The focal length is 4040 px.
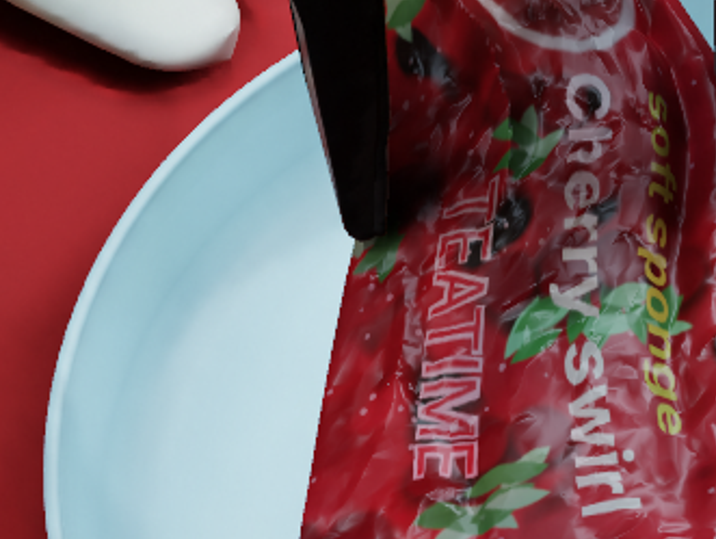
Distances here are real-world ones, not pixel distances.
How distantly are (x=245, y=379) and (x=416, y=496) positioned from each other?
0.145 meters

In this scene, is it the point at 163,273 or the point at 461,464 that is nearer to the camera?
the point at 461,464

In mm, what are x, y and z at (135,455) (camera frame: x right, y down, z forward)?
(-30, 25, 540)

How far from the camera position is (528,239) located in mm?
424

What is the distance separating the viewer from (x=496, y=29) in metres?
0.444

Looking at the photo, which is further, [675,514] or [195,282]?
[195,282]

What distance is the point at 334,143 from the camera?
41.9 cm

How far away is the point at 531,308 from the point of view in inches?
16.51

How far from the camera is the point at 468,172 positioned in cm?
43.2

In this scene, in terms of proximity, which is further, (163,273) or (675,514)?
(163,273)

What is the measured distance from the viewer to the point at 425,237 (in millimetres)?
429

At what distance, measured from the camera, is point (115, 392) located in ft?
1.770

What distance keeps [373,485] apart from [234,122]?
0.152 m

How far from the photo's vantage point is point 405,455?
16.27 inches

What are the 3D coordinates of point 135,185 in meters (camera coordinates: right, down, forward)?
(-0.032, -0.012, 0.577)

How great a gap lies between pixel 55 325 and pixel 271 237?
0.033 meters

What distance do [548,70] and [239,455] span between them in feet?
0.392

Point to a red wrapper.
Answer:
[496, 470]
